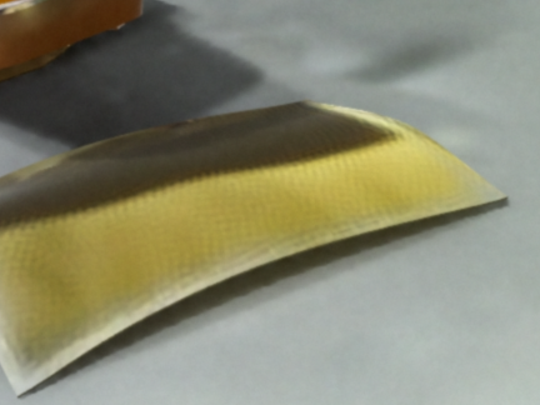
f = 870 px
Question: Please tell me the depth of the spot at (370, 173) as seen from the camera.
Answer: about 14.8 centimeters

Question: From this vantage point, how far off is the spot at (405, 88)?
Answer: about 18.7 centimeters

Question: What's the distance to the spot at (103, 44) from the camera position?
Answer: about 21.5 centimeters

